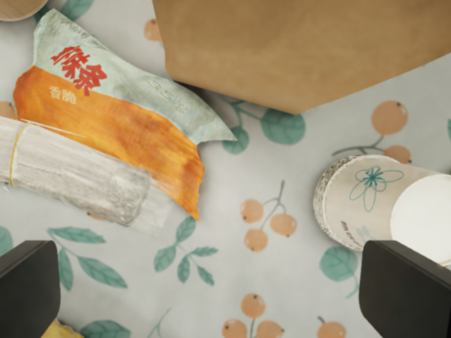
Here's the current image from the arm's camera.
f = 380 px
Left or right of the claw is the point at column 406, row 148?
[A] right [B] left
A
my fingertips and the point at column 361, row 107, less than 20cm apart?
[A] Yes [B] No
B
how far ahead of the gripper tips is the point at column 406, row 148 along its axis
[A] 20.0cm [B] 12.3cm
A
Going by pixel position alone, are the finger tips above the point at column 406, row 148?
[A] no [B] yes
A
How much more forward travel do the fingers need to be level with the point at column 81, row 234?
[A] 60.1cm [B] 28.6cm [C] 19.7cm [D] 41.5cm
C
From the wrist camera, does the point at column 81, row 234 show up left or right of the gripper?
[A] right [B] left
B
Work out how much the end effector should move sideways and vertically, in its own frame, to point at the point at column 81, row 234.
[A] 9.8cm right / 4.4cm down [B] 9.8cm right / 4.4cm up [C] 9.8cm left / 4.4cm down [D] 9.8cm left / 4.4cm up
C
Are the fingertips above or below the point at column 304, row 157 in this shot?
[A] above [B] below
B
